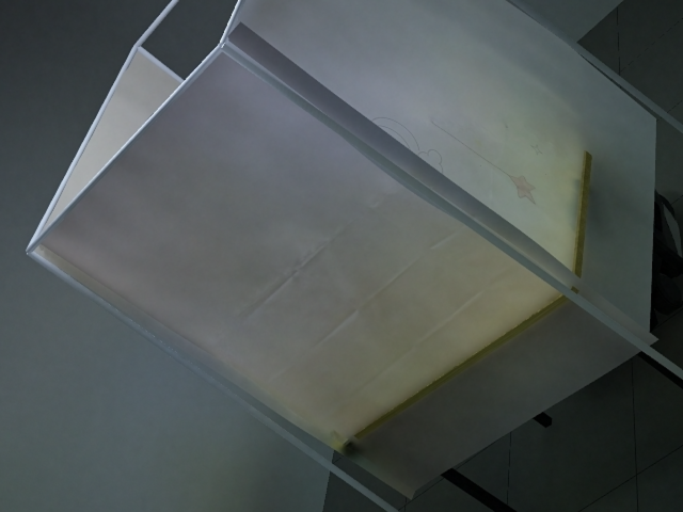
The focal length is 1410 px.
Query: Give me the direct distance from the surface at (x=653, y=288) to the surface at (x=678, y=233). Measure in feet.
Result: 1.2 feet
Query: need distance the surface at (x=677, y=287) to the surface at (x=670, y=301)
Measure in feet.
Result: 0.3 feet
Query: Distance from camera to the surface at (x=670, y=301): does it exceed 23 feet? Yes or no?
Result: no
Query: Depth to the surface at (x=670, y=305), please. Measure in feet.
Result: 15.4 feet
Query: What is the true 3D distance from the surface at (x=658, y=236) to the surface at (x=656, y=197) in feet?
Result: 0.7 feet
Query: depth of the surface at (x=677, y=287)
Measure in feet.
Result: 15.6 feet
